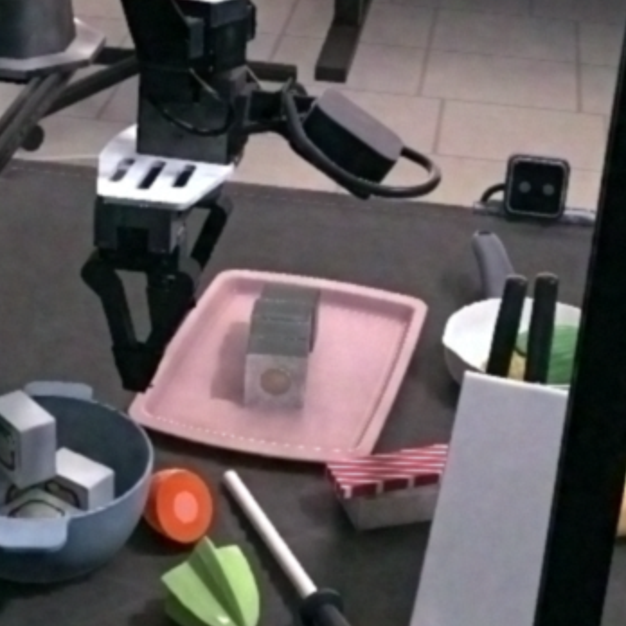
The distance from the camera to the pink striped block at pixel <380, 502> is 92.7cm.
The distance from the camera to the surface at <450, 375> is 108.8cm.
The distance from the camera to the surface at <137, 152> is 80.6cm.
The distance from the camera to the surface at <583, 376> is 50.8cm.
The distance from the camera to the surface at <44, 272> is 117.9cm.
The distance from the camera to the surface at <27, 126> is 139.3cm.
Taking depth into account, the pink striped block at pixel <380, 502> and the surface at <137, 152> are 24.9cm apart.
